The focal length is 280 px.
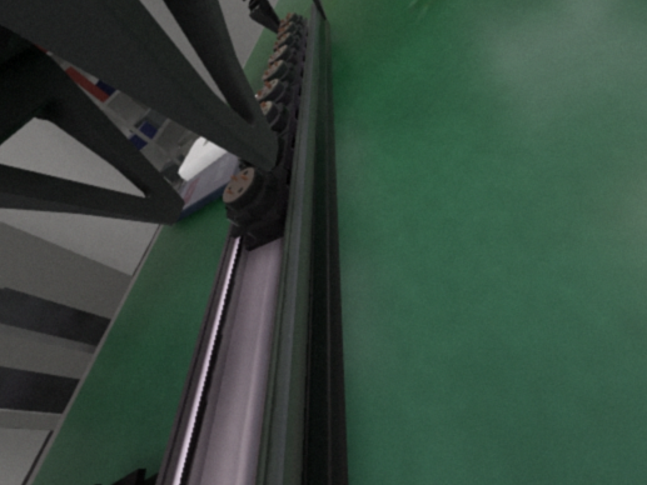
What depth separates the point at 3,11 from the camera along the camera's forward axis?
0.043 metres

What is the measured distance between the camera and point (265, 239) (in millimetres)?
179

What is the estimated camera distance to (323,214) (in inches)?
6.99

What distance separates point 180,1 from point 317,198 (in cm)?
11.5

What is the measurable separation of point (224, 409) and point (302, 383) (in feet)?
0.163

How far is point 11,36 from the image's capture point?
8.5 cm

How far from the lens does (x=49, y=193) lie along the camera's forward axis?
9.4 cm

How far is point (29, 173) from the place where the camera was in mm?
92

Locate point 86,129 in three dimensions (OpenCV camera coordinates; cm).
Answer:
(-9.7, -4.7, 11.2)

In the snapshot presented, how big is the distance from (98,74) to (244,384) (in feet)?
0.422

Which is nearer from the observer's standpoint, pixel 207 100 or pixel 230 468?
pixel 207 100

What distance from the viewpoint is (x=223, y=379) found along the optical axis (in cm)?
14.6

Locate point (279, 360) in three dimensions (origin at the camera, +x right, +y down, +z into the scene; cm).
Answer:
(-1.8, 4.5, 11.5)

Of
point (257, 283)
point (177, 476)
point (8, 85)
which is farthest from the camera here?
point (257, 283)

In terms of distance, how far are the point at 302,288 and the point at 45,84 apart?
0.419ft

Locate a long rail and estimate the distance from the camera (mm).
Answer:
[223, 454], 125 mm

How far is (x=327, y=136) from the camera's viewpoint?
0.236 m
